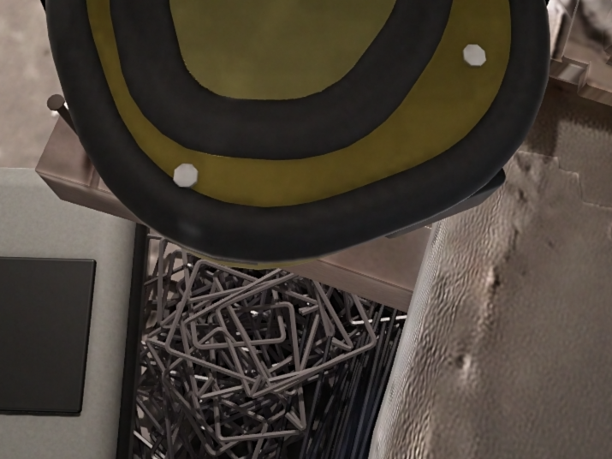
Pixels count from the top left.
Query: Depth of point (x=117, y=400) from the viewer?
Result: About 101.3 cm
Query: Can you tell how far point (x=84, y=40) is from the camera?
Result: About 10.5 cm
Query: how far between point (x=319, y=170) and point (x=117, y=400)
Result: About 97.2 cm
Query: Point (x=319, y=170) closer than 7 cm to the lens? Return a boolean.
Result: False
Query: Point (x=102, y=37) — depth?
Result: About 10.6 cm
Query: Is point (x=415, y=110) nearer than 6.2 cm to the camera or not? Return a boolean.
Result: False
Query: Farther one, point (x=99, y=283) or point (x=339, y=272)?
Result: Point (x=99, y=283)
Query: Can you measure point (x=415, y=110) to point (x=99, y=283)?
Result: About 95.8 cm
